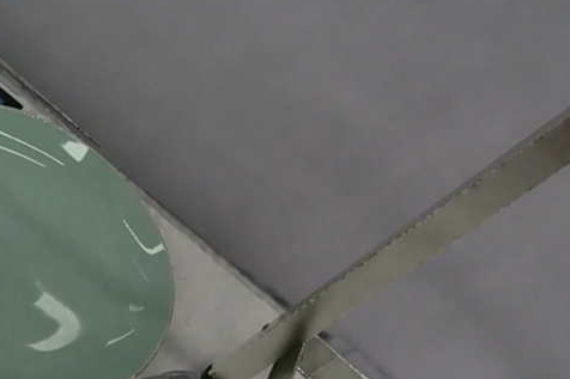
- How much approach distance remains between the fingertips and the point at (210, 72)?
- ~39.4cm
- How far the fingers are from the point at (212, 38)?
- ~40.8cm
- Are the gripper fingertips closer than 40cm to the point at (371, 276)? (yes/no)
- yes
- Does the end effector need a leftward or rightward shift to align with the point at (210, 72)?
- left
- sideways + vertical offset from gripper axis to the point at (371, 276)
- 3.3cm to the right / 15.6cm down
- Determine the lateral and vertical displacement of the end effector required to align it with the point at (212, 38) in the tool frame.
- 6.6cm to the left / 8.5cm down
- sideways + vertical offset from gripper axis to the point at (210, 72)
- 7.0cm to the left / 11.0cm down
